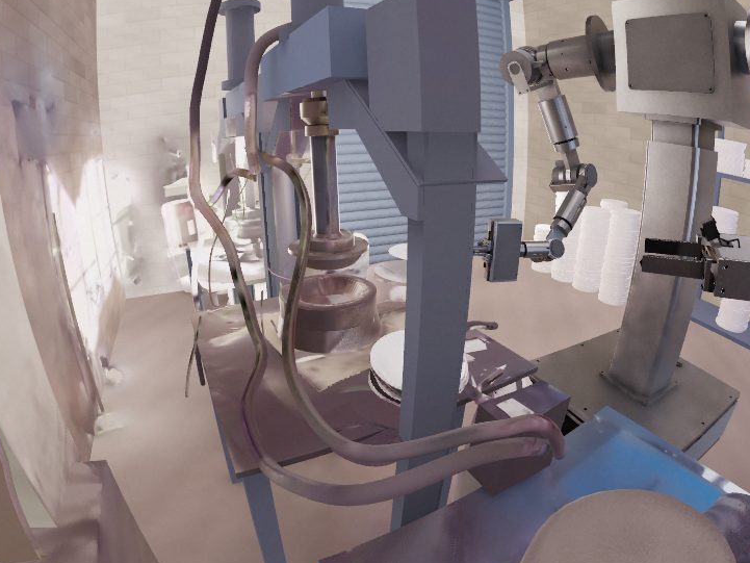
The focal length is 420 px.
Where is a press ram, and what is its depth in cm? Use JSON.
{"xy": [324, 160], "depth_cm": 75.7}
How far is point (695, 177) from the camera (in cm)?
64.8
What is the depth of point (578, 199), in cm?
109.4
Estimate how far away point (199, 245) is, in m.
1.245
